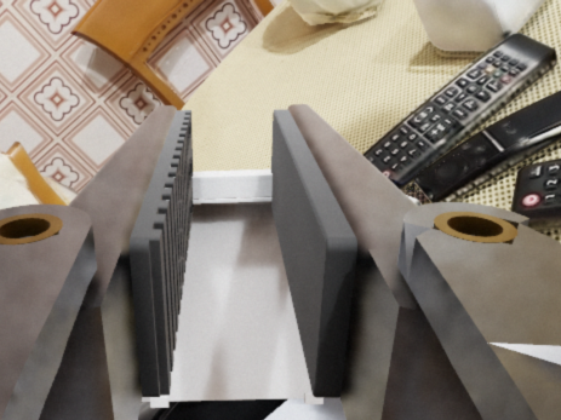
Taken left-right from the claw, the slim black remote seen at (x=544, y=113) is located 22.0 cm to the right.
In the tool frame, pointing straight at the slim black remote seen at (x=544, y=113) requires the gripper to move down.
